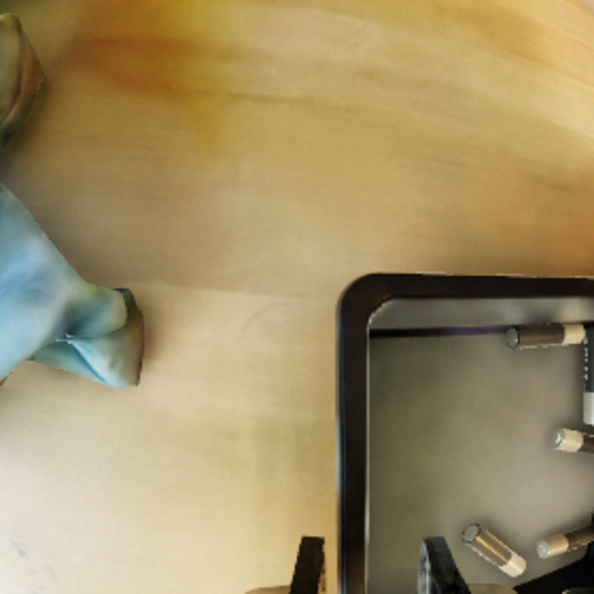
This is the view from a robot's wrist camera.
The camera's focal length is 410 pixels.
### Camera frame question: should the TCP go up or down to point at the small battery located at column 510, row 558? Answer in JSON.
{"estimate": "down"}

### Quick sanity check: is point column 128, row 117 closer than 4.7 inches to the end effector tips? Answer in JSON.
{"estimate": false}

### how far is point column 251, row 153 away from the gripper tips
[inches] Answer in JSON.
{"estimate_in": 6.1}

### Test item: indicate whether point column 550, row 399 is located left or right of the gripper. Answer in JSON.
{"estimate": "right"}

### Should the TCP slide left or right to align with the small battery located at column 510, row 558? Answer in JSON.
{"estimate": "right"}

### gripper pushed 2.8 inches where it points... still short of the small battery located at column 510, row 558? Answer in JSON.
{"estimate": false}

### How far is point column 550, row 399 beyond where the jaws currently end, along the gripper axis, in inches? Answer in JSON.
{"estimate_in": 2.7}

